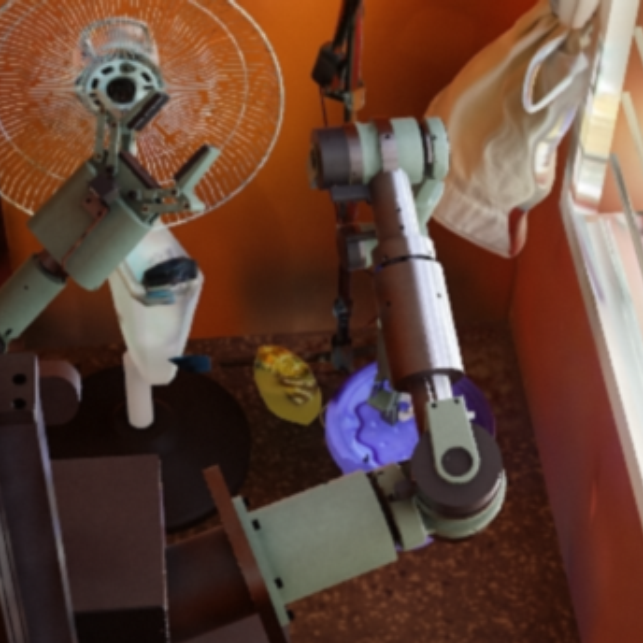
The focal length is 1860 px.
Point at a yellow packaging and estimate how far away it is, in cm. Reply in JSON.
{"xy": [288, 384], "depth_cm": 269.8}
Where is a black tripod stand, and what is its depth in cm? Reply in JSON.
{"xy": [335, 66], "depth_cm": 226.3}
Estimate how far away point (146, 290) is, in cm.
234.8
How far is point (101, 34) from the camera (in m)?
2.212
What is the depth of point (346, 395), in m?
2.556
